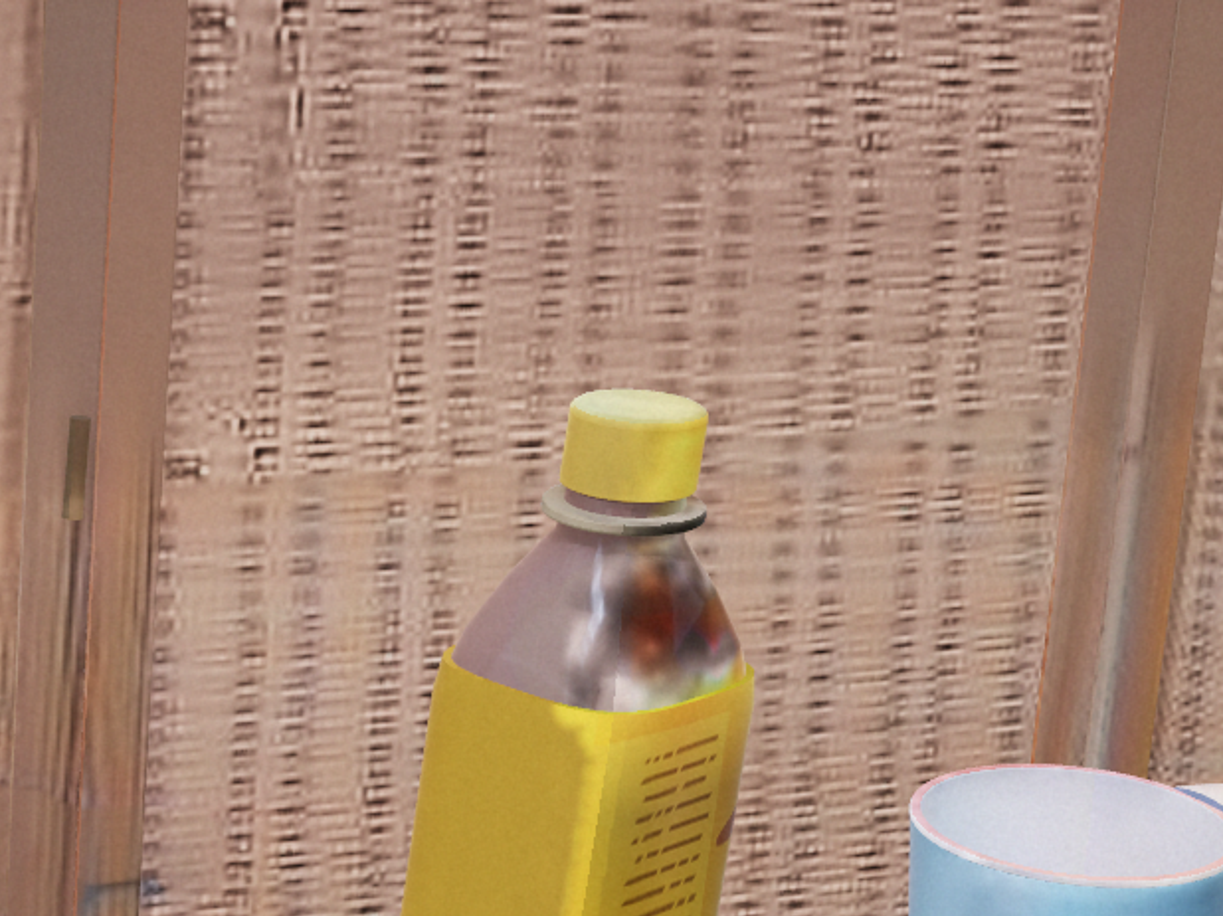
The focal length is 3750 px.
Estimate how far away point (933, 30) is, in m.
1.516
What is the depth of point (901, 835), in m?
1.647
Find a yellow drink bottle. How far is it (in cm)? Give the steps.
Location: (620, 715)
Edges: (411, 844), (720, 898)
Size in the image = sqrt((720 - 411)^2 + (898 - 844)^2) = 314 px
Physical size: about 7.0 cm
Depth = focal length * physical size / size in the image = 3750 * 7.0 / 314 = 83.6 cm
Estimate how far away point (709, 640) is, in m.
0.811
